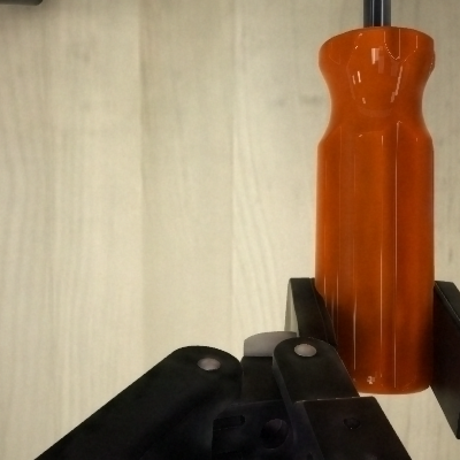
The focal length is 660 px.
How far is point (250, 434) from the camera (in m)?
0.120
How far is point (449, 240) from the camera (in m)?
0.294
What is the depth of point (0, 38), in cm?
30.4
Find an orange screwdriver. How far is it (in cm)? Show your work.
Location: (367, 258)
Edges: (316, 196), (434, 197)
Span in the image = sqrt((434 - 316)^2 + (197 - 196)^2) = 118 px
Physical span: about 2.7 cm
Distance = focal length * physical span / span in the image = 660 * 2.7 / 118 = 15.1 cm
